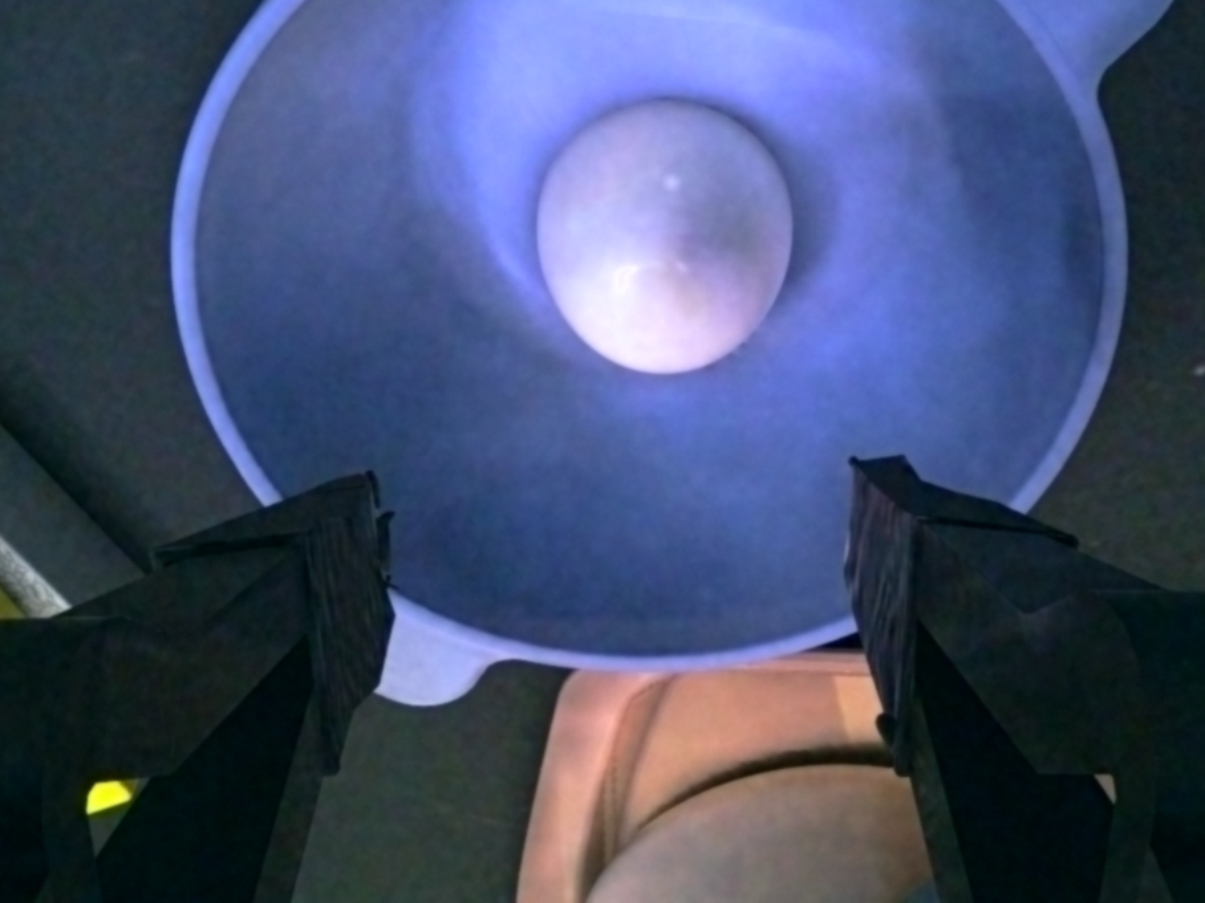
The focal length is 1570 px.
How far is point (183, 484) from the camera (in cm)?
28.1
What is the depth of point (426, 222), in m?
0.25
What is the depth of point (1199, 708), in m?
0.10
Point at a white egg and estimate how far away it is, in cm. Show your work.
Location: (681, 285)
Edges: (664, 101), (664, 373)
Size in pixels = 373 − 101 = 272 px
Real size ≈ 4.1 cm
Depth = focal length × real size / size in pixels = 1570 × 4.1 / 272 = 23.7 cm
